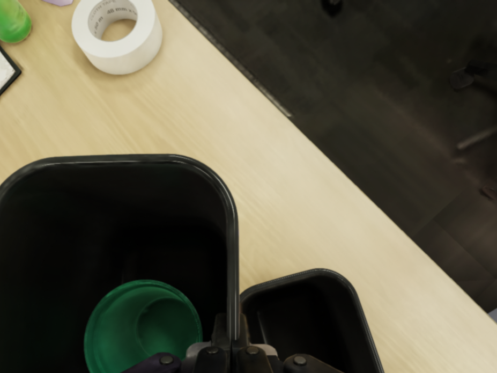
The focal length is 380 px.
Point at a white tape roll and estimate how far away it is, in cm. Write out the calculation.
Position in the image: (101, 13)
Endpoints: (73, 37), (162, 37)
Span in pixels = 162 - 73 = 89 px
Physical span ≈ 13.6 cm
Distance from the camera = focal length · physical span / span in pixels = 380 · 13.6 / 89 = 58.1 cm
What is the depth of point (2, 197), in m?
0.194
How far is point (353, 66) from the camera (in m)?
1.411
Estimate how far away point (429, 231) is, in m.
1.254
